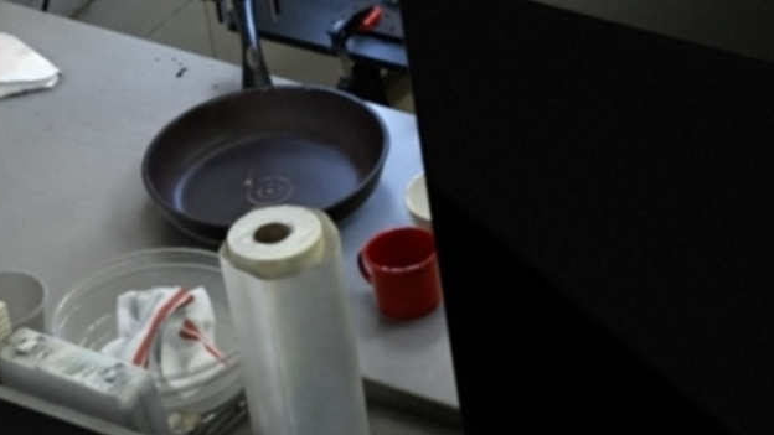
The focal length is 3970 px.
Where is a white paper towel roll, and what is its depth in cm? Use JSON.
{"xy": [282, 276], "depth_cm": 439.5}
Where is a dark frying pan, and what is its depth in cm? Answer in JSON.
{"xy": [238, 161], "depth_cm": 505.1}
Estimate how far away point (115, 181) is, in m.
5.058
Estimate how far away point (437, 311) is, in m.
4.753
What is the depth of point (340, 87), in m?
5.152
